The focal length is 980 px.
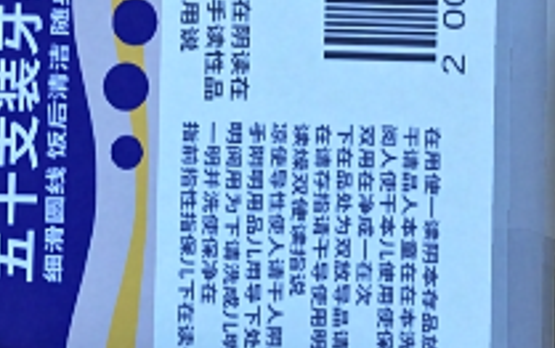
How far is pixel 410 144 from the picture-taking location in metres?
0.089

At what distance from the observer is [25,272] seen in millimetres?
83

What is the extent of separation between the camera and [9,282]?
0.083 meters

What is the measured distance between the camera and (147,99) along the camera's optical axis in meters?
0.085

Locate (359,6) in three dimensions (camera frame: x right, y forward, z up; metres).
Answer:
(0.007, 0.088, 0.015)

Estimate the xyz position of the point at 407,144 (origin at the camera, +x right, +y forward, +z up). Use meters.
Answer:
(0.011, 0.089, 0.003)

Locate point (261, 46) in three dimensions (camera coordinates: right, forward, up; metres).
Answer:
(-0.001, 0.087, 0.011)

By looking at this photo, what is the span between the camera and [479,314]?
9.0 cm

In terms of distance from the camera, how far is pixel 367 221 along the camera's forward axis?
88 mm

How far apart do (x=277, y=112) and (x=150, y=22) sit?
0.54 inches

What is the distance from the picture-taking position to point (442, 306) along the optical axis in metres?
0.089

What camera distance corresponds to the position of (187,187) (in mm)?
86

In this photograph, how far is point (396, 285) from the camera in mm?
89
